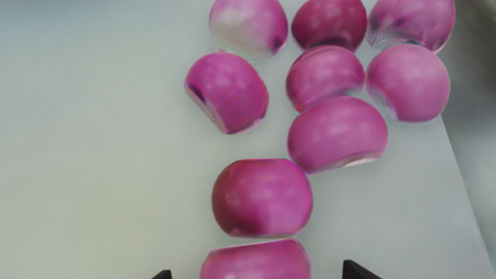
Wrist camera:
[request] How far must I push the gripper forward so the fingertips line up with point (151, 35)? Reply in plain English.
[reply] Roughly 9.8 cm.
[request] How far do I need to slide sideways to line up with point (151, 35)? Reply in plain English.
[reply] Just about 6.3 cm left.
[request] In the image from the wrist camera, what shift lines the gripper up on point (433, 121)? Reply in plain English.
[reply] Move 10.1 cm right and 5.0 cm up to align with point (433, 121).
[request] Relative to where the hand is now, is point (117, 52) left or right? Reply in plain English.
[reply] Left, that's it.
